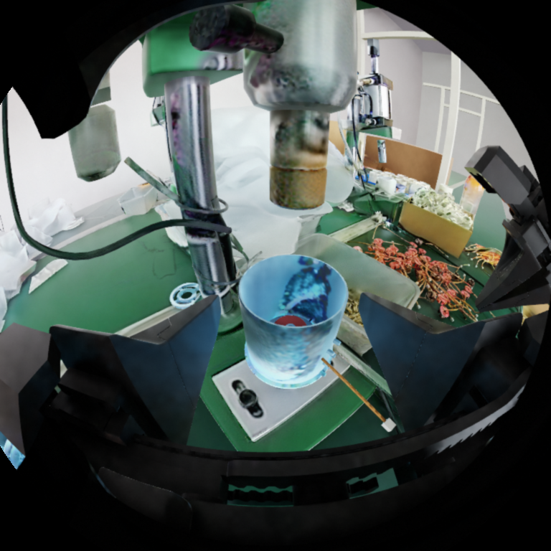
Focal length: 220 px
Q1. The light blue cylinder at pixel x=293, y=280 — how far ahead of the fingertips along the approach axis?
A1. approximately 21 mm

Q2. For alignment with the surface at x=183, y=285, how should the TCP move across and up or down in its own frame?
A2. left 144 mm, down 79 mm

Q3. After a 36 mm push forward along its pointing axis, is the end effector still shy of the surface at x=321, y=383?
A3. nope

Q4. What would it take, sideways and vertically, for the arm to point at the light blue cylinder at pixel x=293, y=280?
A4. right 3 mm, up 4 mm

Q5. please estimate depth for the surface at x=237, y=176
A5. approximately 448 mm

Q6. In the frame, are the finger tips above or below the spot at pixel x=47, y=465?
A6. above

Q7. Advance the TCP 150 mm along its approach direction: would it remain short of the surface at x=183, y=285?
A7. yep

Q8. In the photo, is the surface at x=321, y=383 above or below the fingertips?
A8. below

